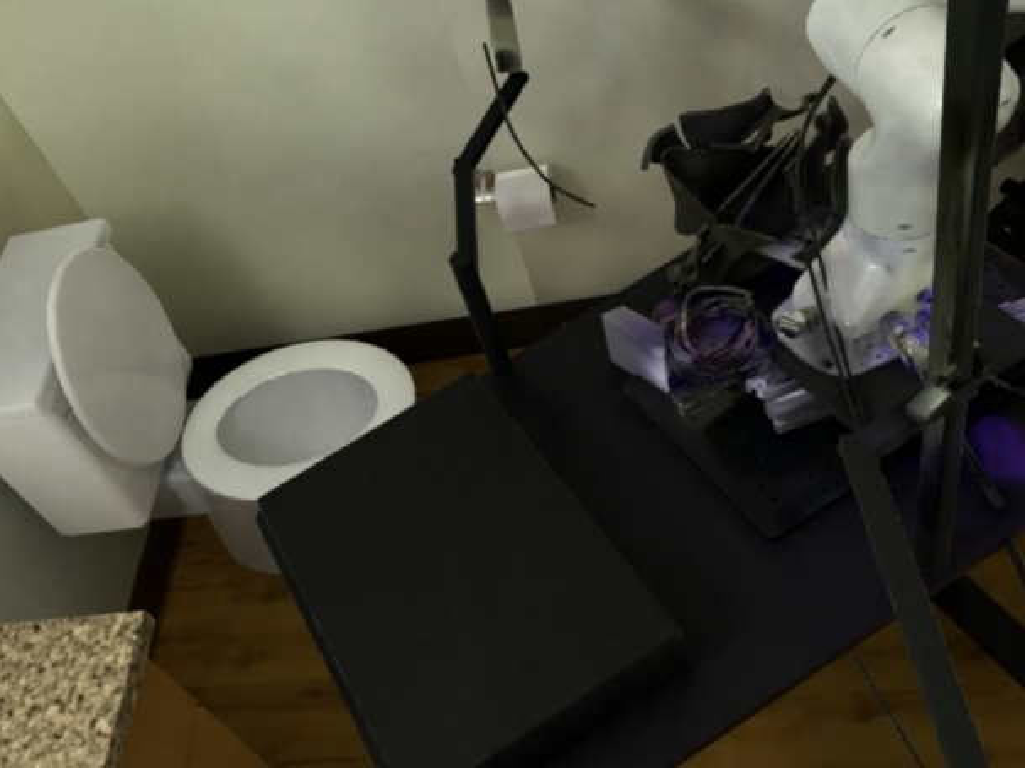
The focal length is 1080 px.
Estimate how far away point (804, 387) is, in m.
1.260
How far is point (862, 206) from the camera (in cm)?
116.1
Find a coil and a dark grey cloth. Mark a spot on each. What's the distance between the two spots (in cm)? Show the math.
Coil: pixel (696, 313), depth ≈ 134.6 cm
Dark grey cloth: pixel (762, 208), depth ≈ 145.0 cm
Difference across the image ≈ 18.6 cm
Depth difference = 145.0 - 134.6 = 10.4 cm
Straight-line distance = sqrt(difference across the image^2 + depth difference^2) = sqrt(18.6^2 + 10.4^2) = 21.3 cm
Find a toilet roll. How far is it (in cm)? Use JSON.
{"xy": [520, 194], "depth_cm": 204.2}
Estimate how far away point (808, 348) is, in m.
1.271
